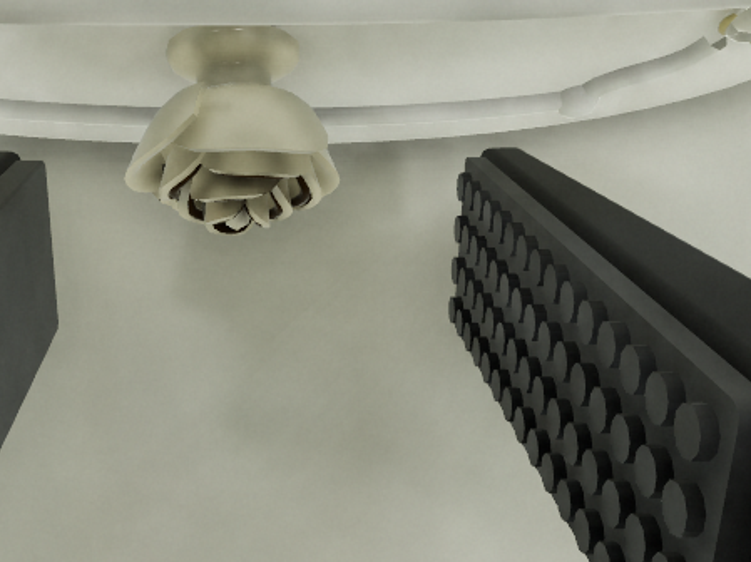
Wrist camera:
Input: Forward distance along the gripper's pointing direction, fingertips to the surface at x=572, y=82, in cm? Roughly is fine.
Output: 3 cm
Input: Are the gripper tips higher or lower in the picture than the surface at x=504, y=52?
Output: lower
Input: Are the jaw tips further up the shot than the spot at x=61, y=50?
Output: no
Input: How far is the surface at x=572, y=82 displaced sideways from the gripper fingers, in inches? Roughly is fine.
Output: 2 in right
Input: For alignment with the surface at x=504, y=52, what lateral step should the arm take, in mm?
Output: 32 mm right
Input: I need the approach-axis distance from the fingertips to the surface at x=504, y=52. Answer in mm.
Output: 16 mm
